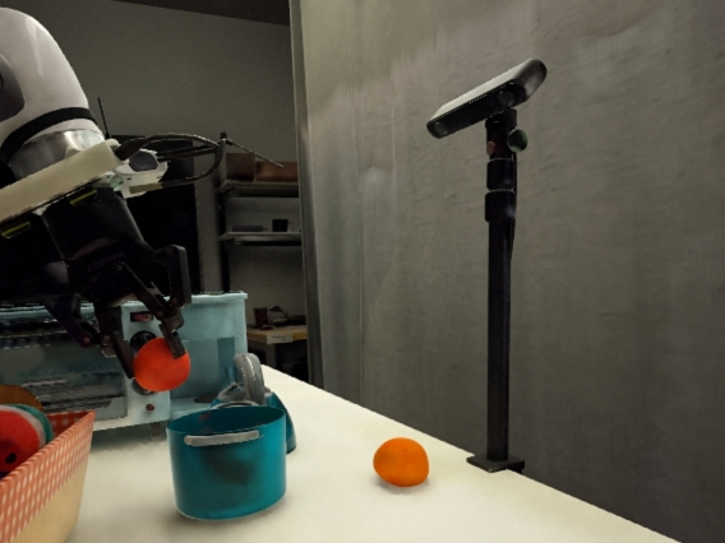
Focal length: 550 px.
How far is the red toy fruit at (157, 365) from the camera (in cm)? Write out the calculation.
Real size ≈ 5.2 cm
Opposite edges: (137, 352), (182, 382)
Size in the image = sqrt((182 - 137)^2 + (382 - 352)^2) = 54 px
Depth = focal length * real size / size in the image = 550 * 5.2 / 54 = 53.0 cm
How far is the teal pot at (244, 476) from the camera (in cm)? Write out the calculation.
Real size ≈ 10.7 cm
Opposite edges: (170, 461), (285, 459)
Size in the image = sqrt((285 - 170)^2 + (461 - 459)^2) = 115 px
Depth = focal length * real size / size in the image = 550 * 10.7 / 115 = 51.2 cm
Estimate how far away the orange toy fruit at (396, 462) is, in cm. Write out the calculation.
Real size ≈ 5.7 cm
Opposite edges: (372, 462), (428, 462)
Size in the image = 428 - 372 = 56 px
Depth = focal length * real size / size in the image = 550 * 5.7 / 56 = 56.0 cm
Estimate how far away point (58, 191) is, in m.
0.43
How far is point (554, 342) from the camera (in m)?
1.09
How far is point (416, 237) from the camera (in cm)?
154.7
